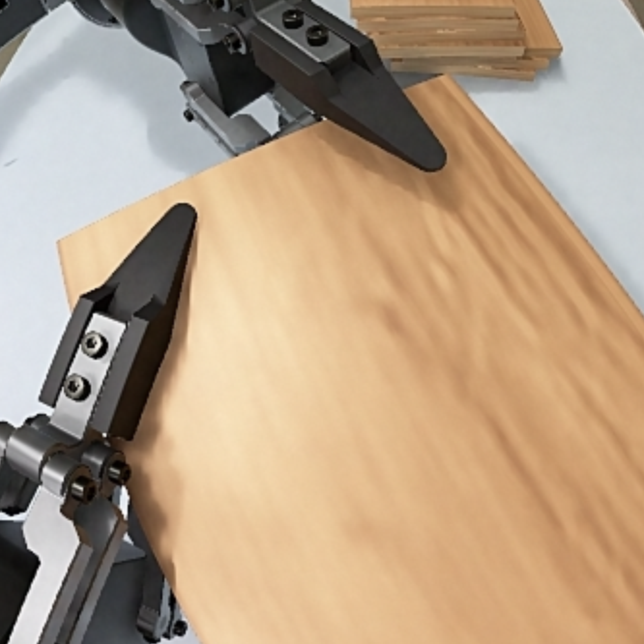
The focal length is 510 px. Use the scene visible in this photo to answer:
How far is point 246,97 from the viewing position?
17.7cm

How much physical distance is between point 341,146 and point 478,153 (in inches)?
1.48

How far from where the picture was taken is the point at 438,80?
0.14 m

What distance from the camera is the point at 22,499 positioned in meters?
0.09

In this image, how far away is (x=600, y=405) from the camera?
102 mm

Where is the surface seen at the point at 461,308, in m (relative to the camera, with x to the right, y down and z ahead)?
(0.032, -0.003, 0.113)

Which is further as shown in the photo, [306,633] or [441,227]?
[441,227]

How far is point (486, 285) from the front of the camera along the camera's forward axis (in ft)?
0.37

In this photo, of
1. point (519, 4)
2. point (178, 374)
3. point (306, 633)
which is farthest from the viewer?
point (519, 4)

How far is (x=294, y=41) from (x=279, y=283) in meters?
0.06

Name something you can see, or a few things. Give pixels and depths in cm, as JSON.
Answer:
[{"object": "tan board", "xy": [393, 8], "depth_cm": 30.9}]

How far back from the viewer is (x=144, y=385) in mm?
109

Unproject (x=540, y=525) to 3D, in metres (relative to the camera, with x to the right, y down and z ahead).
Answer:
(0.044, 0.045, 0.096)

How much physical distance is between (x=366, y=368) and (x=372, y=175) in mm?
51

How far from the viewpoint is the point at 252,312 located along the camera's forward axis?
0.384ft

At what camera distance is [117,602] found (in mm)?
108

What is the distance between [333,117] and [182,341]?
0.211 ft

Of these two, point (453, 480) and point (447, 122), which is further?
point (447, 122)
